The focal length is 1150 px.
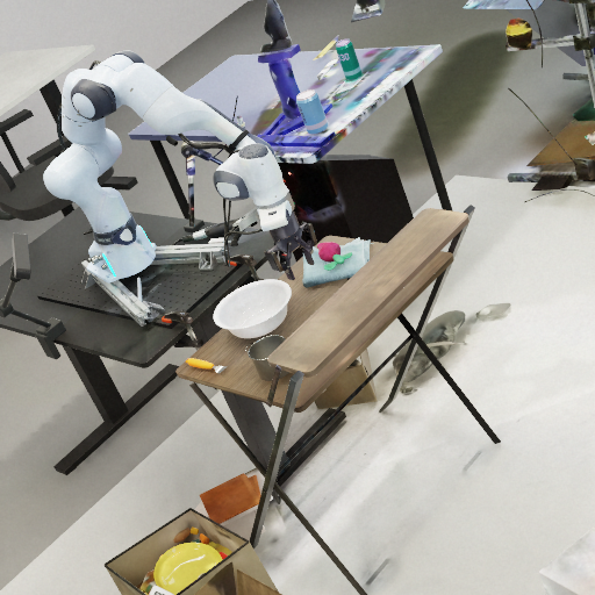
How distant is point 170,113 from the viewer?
271.8cm

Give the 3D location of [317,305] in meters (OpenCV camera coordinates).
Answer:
(0.052, 0.019, 2.918)

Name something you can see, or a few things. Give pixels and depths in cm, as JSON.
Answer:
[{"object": "beetroot plushie", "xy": [328, 248], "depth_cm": 301.0}, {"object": "blue can", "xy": [318, 121], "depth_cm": 359.1}, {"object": "white bowl", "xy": [258, 315], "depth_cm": 296.2}, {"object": "green can", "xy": [353, 69], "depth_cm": 386.8}]

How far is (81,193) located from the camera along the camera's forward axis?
3.04 meters

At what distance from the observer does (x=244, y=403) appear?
3.28 meters

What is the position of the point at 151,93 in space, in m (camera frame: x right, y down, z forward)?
(-0.345, -0.482, 2.712)

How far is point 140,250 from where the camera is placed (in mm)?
3194

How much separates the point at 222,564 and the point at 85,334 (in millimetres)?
737

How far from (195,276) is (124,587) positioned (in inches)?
33.62

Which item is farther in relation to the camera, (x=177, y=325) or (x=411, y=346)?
(x=411, y=346)

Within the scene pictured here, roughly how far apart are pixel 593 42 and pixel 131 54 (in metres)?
1.85

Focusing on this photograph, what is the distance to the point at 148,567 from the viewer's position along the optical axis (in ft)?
10.18

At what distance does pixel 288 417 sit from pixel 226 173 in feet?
1.98

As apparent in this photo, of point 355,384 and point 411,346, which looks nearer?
point 411,346

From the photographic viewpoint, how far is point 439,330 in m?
3.70

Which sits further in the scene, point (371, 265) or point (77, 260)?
point (77, 260)

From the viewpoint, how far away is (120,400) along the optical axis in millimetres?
3979

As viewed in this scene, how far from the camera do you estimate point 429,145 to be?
13.592 ft
